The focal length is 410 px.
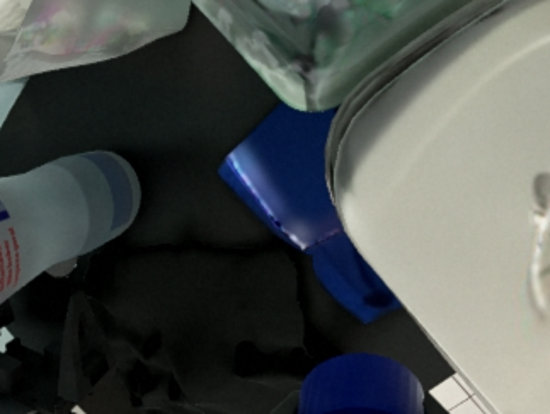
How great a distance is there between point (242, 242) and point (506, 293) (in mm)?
268

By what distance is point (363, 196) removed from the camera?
0.476 ft

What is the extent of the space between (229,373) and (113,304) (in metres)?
0.143

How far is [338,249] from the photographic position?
351 mm

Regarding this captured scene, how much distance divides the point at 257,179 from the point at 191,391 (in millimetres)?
212

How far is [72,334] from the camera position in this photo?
27.3 centimetres

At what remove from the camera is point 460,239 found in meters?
0.137

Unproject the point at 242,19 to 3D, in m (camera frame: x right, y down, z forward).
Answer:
(-0.020, -0.097, 0.200)

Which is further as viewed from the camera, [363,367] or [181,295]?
[181,295]

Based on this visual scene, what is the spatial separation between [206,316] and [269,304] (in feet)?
0.216

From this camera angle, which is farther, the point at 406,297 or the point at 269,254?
the point at 269,254

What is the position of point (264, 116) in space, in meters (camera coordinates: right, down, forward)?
(-0.010, -0.077, 0.349)

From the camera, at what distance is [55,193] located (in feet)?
0.893

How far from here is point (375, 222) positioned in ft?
0.475

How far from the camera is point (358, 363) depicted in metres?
0.087

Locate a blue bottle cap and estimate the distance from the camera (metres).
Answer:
(375, 402), 0.075 metres

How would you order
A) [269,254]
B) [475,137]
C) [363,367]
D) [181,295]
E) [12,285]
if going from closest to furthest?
[363,367] → [475,137] → [12,285] → [269,254] → [181,295]

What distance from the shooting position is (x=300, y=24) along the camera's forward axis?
0.659 feet
